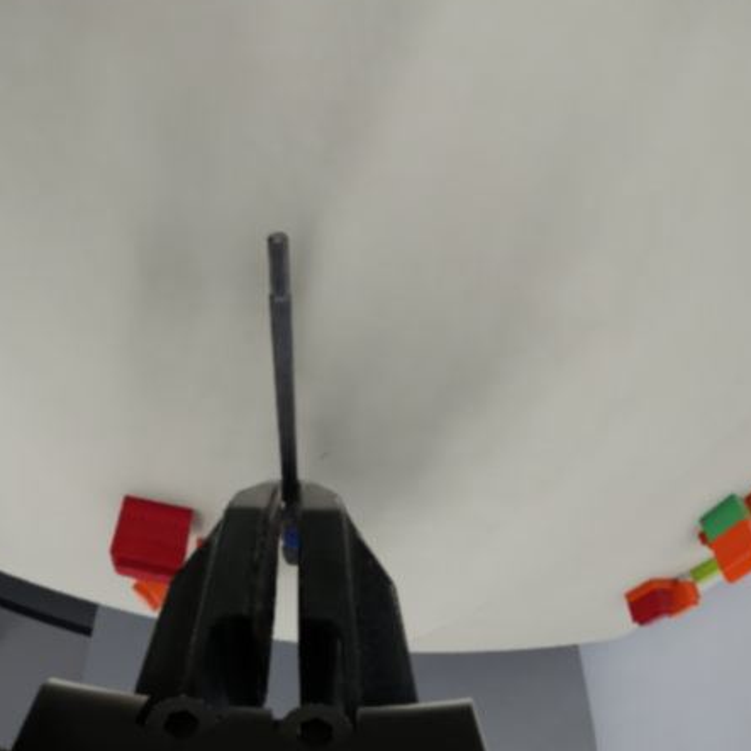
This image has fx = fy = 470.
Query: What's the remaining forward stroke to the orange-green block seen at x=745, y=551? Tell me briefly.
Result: Roughly 45 mm.
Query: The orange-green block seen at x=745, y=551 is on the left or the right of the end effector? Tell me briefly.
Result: Going by the photo, right.
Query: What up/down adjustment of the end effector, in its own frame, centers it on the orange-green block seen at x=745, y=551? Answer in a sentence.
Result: Nudge it 111 mm down.
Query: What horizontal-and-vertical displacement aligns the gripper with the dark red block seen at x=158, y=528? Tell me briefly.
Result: Roughly 59 mm to the left and 62 mm down.
